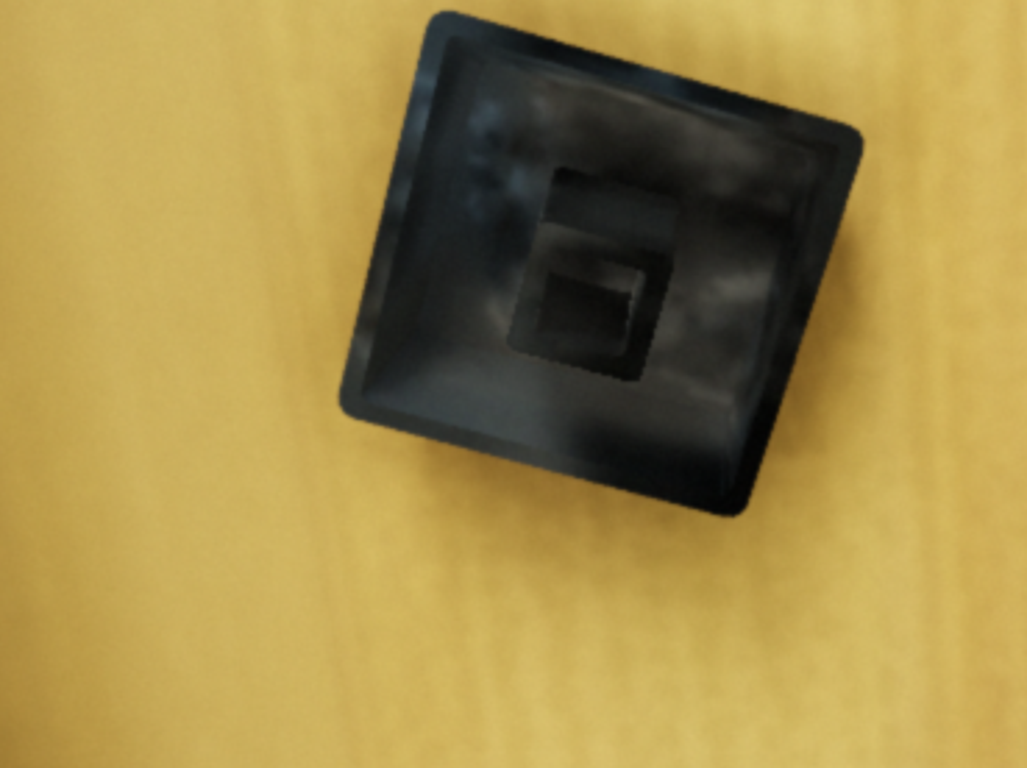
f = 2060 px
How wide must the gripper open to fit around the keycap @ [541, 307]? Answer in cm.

2 cm

